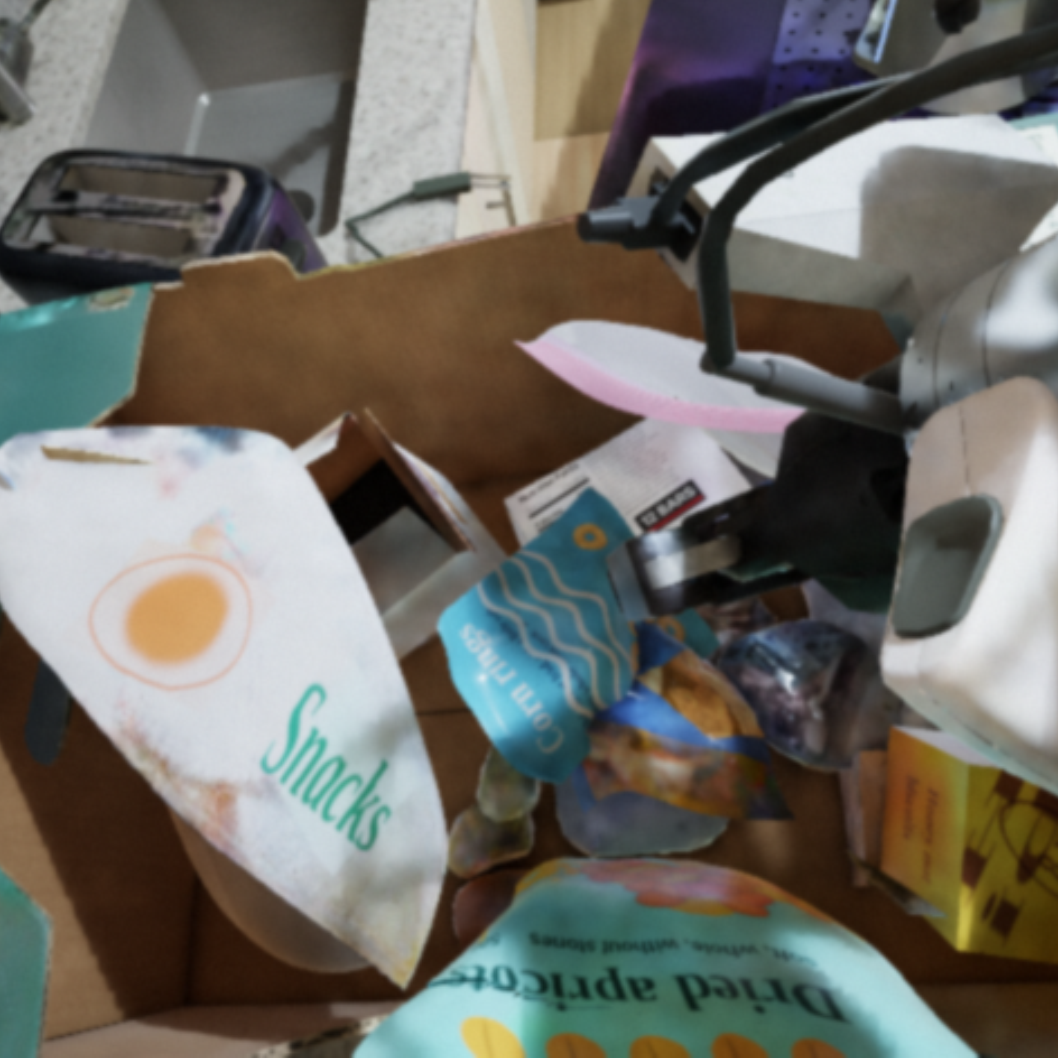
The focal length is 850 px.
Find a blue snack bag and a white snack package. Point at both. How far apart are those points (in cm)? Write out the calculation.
Blue snack bag: at (543, 628), depth ~ 50.4 cm
White snack package: at (216, 646), depth ~ 35.8 cm
Gap across the image ~ 15.2 cm
Depth gap = 50.4 - 35.8 = 14.6 cm
Distance = sqrt(gap across the image**2 + depth gap**2) = sqrt(15.2**2 + 14.6**2) = 21.1 cm
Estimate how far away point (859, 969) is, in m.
0.365
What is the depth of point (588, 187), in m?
1.962
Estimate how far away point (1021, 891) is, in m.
0.406
